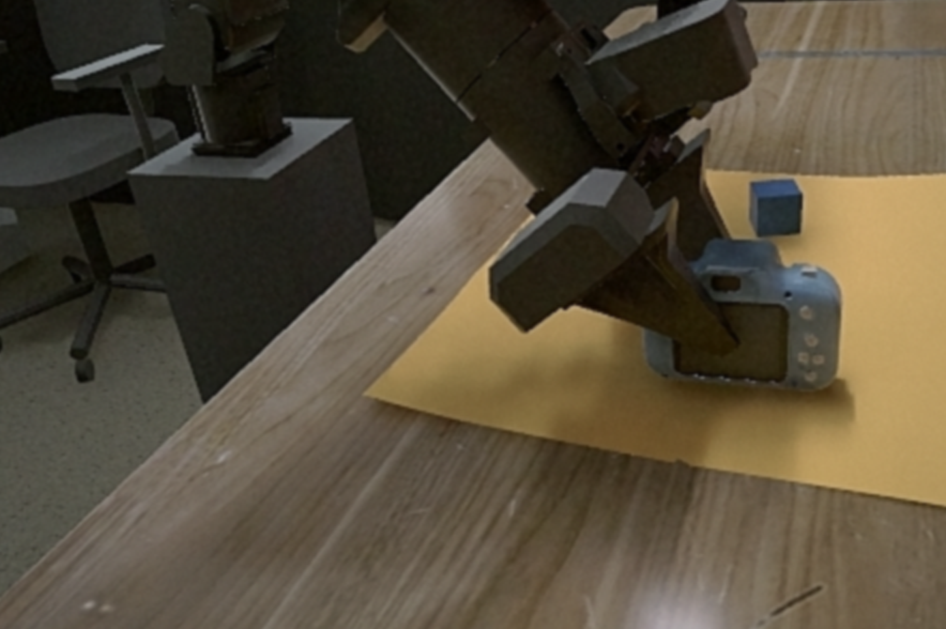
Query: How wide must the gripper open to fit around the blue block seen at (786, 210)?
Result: 29 millimeters
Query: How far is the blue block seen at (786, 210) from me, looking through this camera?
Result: 517 millimeters
